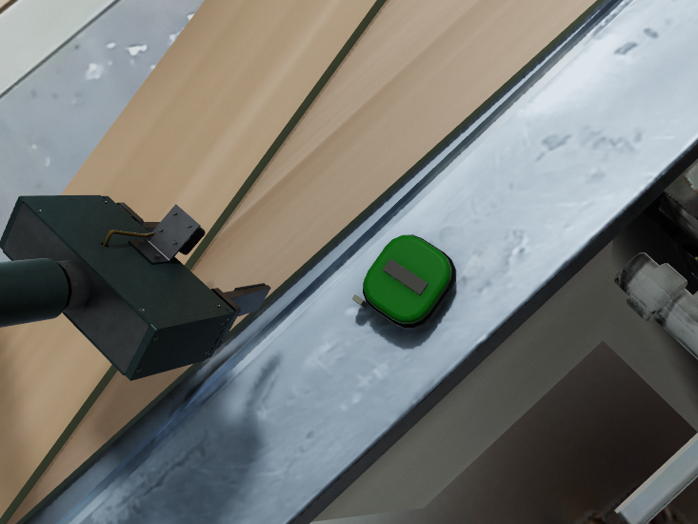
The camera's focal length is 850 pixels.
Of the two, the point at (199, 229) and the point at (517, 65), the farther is the point at (517, 65).
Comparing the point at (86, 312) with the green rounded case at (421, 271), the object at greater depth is the green rounded case at (421, 271).
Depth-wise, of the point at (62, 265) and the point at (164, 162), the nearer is the point at (62, 265).
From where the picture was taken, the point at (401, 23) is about 80cm away.
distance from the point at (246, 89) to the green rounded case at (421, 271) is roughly 25cm
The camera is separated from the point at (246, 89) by 81cm.
